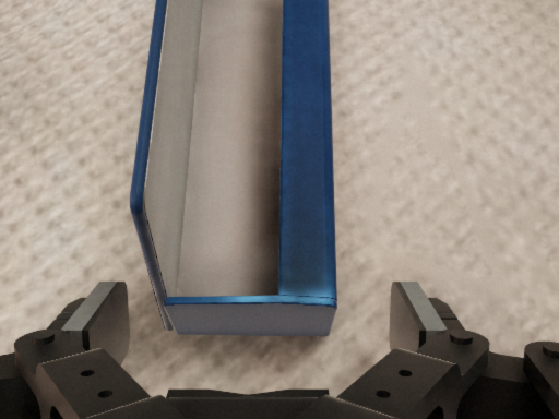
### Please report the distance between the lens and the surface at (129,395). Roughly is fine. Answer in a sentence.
Measured from the camera, the surface at (129,395) is 11 cm away.

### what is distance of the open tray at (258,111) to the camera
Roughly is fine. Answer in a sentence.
In this image, the depth of the open tray at (258,111) is roughly 24 cm.

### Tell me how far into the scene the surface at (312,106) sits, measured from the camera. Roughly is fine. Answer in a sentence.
The camera sees the surface at (312,106) at a depth of 21 cm.

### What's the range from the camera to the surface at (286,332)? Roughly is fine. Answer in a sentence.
Relative to the camera, the surface at (286,332) sits at a depth of 20 cm.

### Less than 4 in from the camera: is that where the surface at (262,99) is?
no

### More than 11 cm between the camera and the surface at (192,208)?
yes

